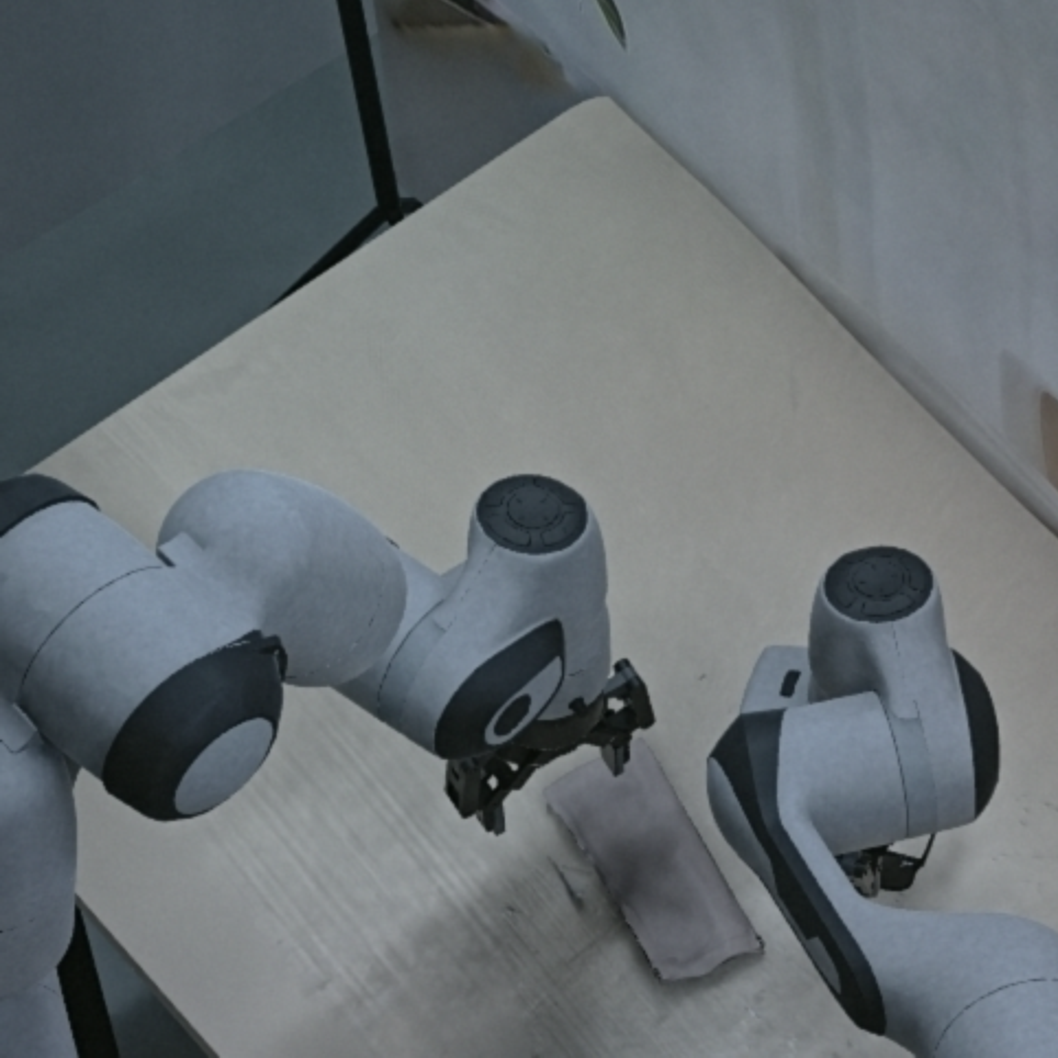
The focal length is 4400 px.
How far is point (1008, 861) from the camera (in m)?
3.086
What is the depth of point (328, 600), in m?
2.439
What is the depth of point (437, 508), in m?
3.236
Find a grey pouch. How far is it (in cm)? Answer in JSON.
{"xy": [626, 813], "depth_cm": 307.5}
